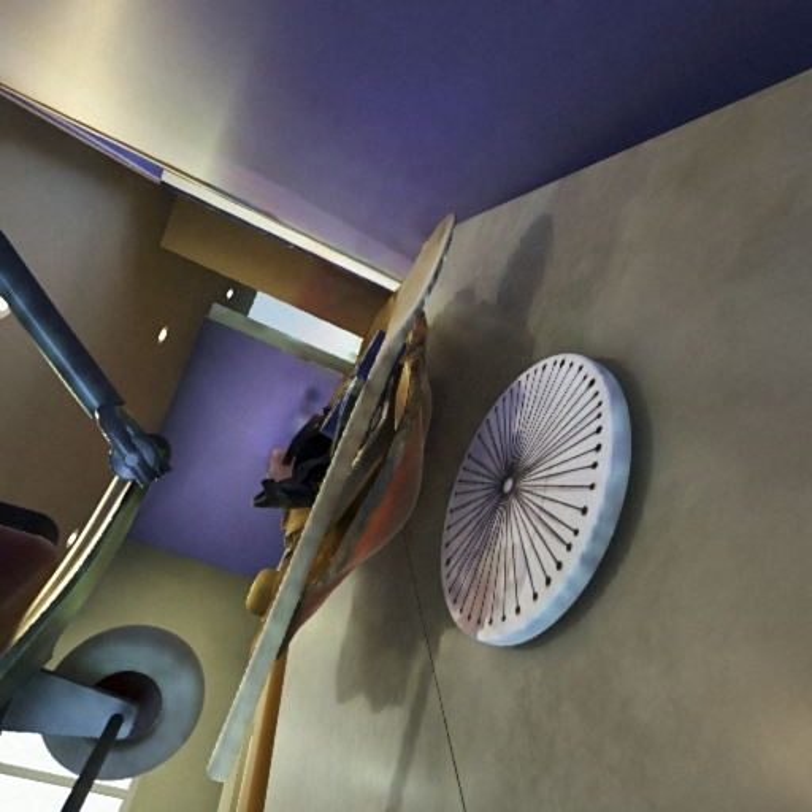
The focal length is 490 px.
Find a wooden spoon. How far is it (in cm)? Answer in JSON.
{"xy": [430, 256], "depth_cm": 29.9}
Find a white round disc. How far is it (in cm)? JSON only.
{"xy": [563, 465], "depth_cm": 14.8}
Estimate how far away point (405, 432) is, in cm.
18.8
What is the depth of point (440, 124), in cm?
30.5
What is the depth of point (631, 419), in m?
0.141
